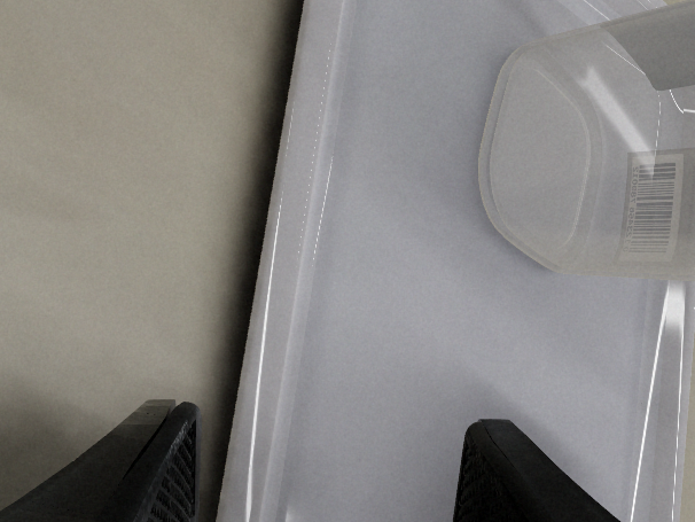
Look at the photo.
From this vantage point, how far off is the point at (412, 191) in centimeters? Number only. 20.5
So how far away from us is the point at (256, 62) in this picture in centimeters? Number only. 17.5
what is distance of the point at (536, 21) to the camera
I need it in centimeters. Number only. 24.3
Give the depth of the point at (301, 187) relative to the camera. I need it in centimeters. Number only. 16.7
Distance of the point at (364, 22) from the lens in centimeters? Number only. 19.4
how far away is the point at (17, 65) from the camera in this shot
I need it in centimeters. Number only. 14.0
